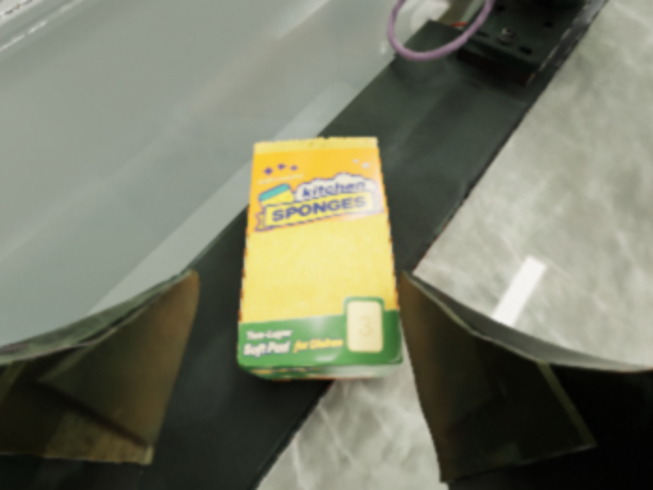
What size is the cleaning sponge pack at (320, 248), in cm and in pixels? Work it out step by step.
Actual size ~ 12.8 cm
Endpoints: (320, 137), (320, 379)
Apparent size = 379 - 137 = 242 px
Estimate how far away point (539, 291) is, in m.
0.220
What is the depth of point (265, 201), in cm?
18.4
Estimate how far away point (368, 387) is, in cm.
20.1
